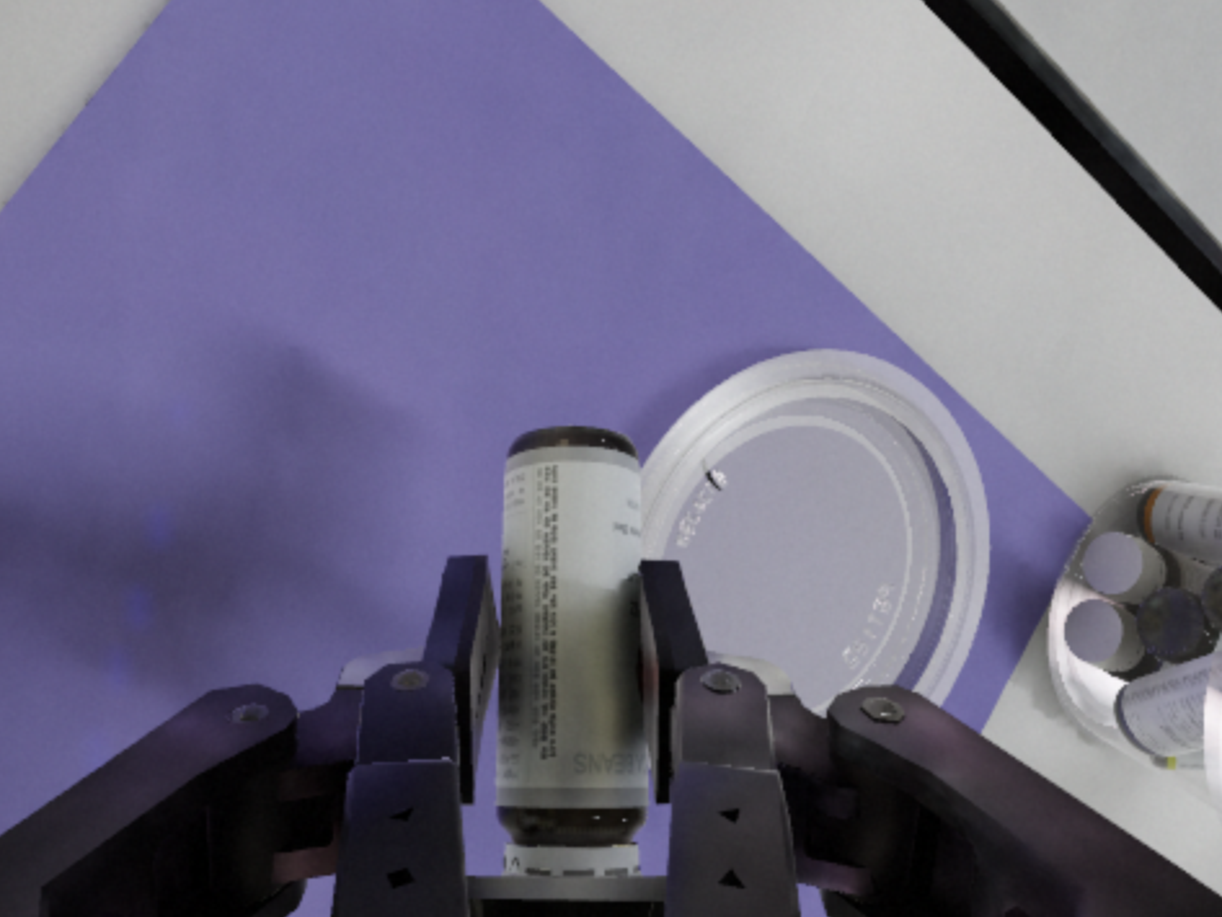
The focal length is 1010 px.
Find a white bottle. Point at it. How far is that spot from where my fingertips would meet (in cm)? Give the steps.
Where the fingertips would meet: pixel (570, 614), depth: about 17.5 cm
White bottle: pixel (587, 510), depth: about 16.6 cm
Forward = object depth - fingertip depth = 16.6 - 17.5 = -0.9 cm
Right of the fingertips: about 0.3 cm
Down from the fingertips: about -2.0 cm
Total distance = sqrt(forward^2 + right^2 + down^2) = sqrt((-0.9)^2 + 0.3^2 + (-2.0)^2) = 2.2 cm
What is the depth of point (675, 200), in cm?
27.3
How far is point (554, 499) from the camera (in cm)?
16.7
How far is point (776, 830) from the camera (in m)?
0.10
